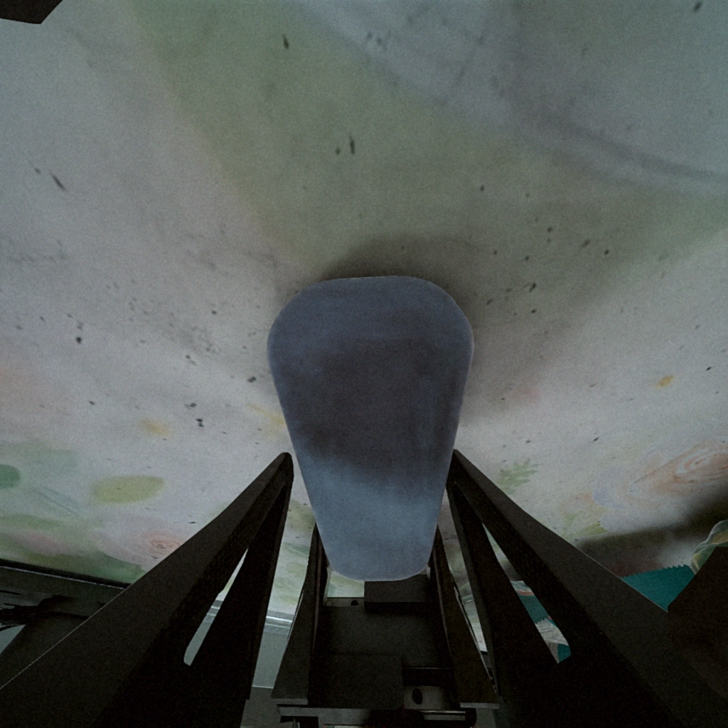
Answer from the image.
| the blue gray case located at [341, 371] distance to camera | 53 mm |
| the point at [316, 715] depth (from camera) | 116 mm |
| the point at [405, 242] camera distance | 71 mm |
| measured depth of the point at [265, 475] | 78 mm |
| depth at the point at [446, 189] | 64 mm |
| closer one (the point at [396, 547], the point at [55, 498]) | the point at [396, 547] |
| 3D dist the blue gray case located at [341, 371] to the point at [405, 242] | 49 mm |
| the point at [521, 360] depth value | 92 mm |
